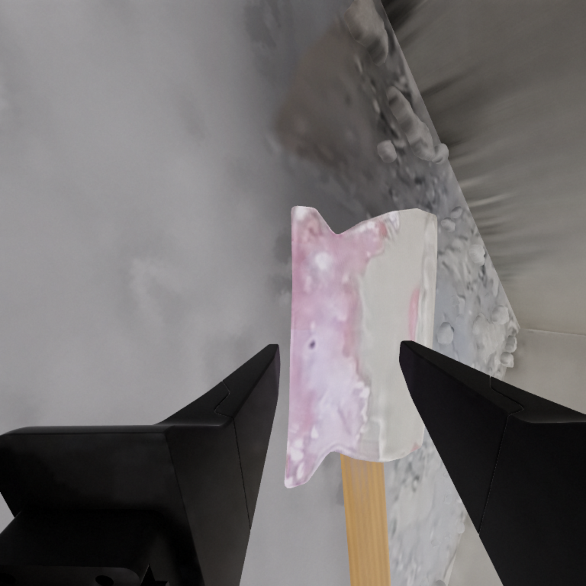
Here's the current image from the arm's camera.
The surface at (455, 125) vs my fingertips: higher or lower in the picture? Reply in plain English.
In the picture, the surface at (455, 125) appears higher than the fingertips.
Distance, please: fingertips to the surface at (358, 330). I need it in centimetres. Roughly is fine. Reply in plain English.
Measured from the fingertips, the surface at (358, 330) is 4 cm away.
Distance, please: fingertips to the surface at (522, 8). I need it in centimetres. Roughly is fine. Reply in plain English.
Measured from the fingertips, the surface at (522, 8) is 25 cm away.
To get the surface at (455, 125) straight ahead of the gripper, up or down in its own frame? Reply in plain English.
To aim directly at the surface at (455, 125), the end effector must shift, in its own frame, up.
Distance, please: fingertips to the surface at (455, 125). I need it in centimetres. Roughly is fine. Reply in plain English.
Measured from the fingertips, the surface at (455, 125) is 26 cm away.
